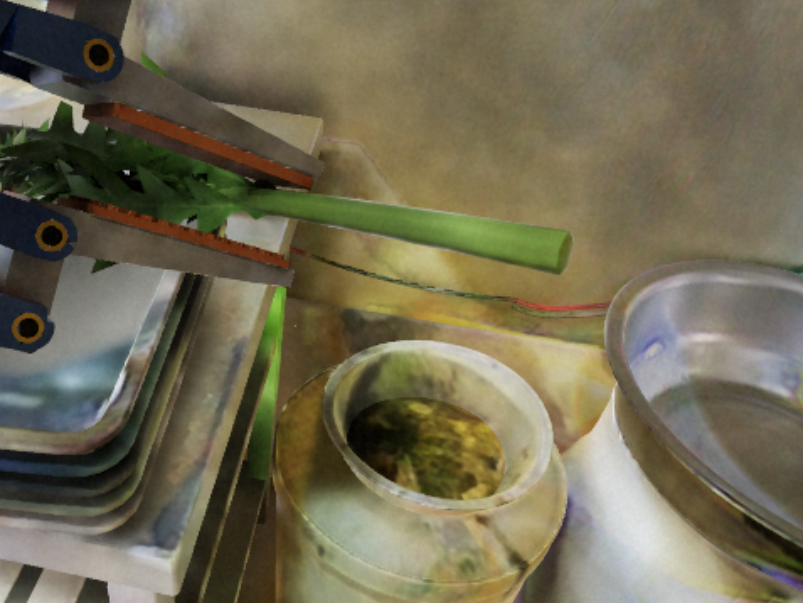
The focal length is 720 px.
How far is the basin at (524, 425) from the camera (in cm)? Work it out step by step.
Actual span ≈ 26.5 cm
Opposite edges: (326, 428), (551, 428)
Span in the image = 551 - 326 = 225 px
Depth = focal length * actual span / span in the image = 720 * 26.5 / 225 = 84.8 cm
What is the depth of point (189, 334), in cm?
49.0
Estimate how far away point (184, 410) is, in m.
0.51
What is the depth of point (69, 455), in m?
0.36
